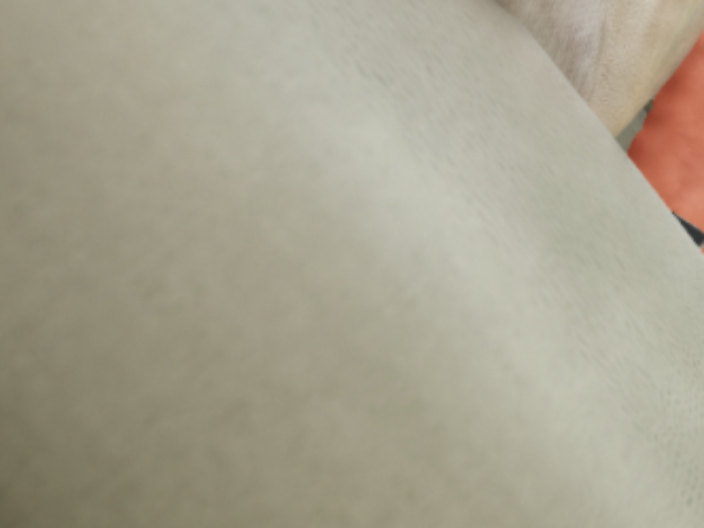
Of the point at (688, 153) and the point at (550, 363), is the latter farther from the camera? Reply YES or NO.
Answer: NO
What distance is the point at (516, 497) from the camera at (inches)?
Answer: The camera is 14.8 inches from the point at (516, 497).
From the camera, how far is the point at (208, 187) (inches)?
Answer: Approximately 14.2 inches.
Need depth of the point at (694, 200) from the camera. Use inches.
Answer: Depth: 32.0 inches.
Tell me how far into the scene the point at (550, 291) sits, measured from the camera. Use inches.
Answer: About 15.7 inches from the camera.
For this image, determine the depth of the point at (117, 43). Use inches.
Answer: Approximately 14.1 inches.
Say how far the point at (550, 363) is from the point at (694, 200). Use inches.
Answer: It comes to 17.7 inches.
